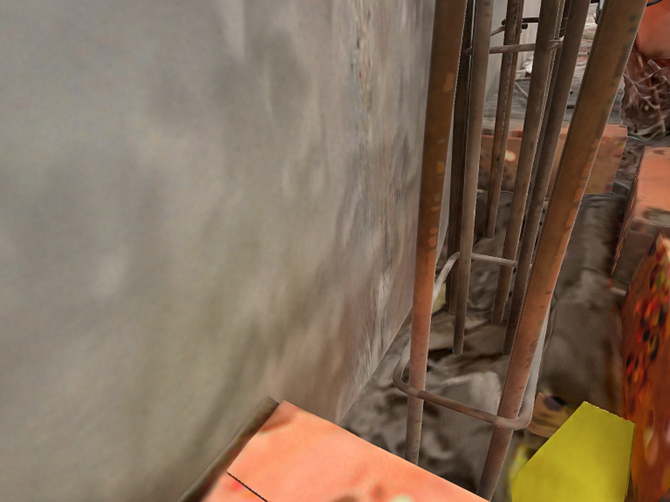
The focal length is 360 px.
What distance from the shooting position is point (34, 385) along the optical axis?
0.338 feet

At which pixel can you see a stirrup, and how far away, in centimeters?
(468, 410), 18.4 centimeters

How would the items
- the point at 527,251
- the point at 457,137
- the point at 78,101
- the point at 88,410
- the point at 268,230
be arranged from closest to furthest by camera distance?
1. the point at 78,101
2. the point at 88,410
3. the point at 268,230
4. the point at 527,251
5. the point at 457,137

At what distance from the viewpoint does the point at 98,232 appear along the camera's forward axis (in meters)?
0.108

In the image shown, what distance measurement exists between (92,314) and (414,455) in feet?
0.700

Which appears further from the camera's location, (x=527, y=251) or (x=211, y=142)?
(x=527, y=251)

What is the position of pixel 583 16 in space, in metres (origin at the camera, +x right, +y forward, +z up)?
(0.126, 0.186, 0.119)

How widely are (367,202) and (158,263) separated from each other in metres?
0.164

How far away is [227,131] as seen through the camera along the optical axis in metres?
0.140

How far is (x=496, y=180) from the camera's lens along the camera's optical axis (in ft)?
1.370

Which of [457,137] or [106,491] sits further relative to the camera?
[457,137]

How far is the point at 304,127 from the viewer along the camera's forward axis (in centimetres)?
18.0

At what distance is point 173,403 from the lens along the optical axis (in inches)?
5.86

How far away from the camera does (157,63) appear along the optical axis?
0.367 feet

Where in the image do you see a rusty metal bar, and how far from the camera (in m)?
(576,22), 0.187 m

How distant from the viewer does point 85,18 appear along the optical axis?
9.3cm

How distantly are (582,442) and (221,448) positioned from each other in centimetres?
20.3

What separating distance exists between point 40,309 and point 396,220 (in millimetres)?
262

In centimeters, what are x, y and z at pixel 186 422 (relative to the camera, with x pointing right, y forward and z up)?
(-6.4, 15.8, -7.4)
